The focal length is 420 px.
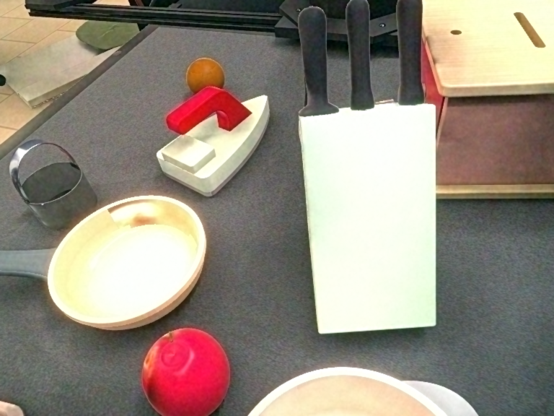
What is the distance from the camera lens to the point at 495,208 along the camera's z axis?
0.34m

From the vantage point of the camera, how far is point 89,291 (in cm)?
32.4

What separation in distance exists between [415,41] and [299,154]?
204 millimetres

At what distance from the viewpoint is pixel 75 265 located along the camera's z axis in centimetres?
33.1

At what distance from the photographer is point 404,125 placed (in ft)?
0.75

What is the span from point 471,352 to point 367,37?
0.664ft

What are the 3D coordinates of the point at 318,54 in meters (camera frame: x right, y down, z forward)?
(0.022, -0.083, 0.226)

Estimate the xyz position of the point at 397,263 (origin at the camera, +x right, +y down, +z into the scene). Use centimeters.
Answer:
(7.2, 3.3, 24.9)

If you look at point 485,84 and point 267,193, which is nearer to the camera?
point 485,84

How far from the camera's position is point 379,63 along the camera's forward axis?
516mm

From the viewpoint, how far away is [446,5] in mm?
360

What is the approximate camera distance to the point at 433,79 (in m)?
0.33

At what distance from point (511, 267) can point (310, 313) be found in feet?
0.49

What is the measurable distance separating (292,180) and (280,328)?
0.15 metres

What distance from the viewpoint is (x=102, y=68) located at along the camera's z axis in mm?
586

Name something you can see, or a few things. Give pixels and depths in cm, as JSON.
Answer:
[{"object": "knife", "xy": [353, 22], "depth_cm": 22.2}, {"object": "silver metal container", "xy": [71, 209], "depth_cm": 36.9}, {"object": "kitchen utensil", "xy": [317, 90], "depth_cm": 23.1}, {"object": "red round toy", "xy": [195, 360], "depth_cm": 22.9}, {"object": "cream toy pan", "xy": [160, 264], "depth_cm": 33.6}]

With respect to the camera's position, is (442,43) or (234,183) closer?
(442,43)
